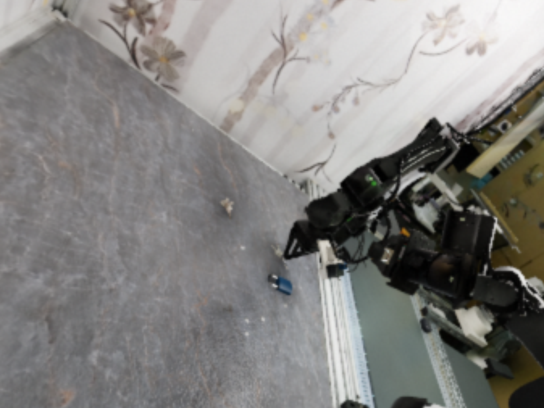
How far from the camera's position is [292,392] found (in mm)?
637

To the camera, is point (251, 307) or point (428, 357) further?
point (428, 357)

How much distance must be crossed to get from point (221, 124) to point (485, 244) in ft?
3.070

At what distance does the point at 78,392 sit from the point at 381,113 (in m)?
1.075

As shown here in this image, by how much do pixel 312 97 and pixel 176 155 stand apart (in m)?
0.472

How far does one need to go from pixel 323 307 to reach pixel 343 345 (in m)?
0.106

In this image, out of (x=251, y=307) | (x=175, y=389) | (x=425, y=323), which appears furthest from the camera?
(x=425, y=323)

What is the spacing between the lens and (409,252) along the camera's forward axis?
1.884ft

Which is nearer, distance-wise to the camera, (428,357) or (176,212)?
(176,212)

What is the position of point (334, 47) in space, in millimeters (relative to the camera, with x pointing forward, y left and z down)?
(1120, -193, -414)

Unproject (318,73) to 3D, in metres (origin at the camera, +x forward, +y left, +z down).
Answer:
(1.161, -0.154, -0.358)

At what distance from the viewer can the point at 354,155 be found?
129.9 cm

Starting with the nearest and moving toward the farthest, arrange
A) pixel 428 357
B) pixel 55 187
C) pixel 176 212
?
pixel 55 187
pixel 176 212
pixel 428 357

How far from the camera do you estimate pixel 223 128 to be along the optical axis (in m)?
1.267

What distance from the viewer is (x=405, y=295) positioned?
4.007 feet

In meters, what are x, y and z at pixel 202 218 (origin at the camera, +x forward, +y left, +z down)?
(0.835, 0.130, 0.041)

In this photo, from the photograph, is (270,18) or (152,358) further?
(270,18)

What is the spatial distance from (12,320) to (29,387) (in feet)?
0.278

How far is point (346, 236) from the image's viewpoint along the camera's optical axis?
1.045 metres

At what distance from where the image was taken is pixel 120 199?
0.733m

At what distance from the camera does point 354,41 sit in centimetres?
110.8

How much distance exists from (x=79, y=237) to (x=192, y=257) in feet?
0.587

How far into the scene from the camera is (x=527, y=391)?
161.6 centimetres
